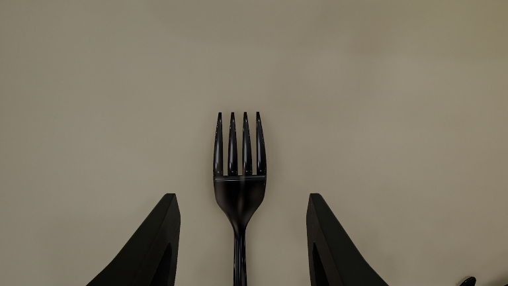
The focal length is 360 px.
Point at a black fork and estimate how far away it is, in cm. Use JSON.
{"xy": [247, 194], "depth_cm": 16.1}
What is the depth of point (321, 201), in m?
0.108
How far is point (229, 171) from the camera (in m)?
0.154
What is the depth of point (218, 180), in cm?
15.5
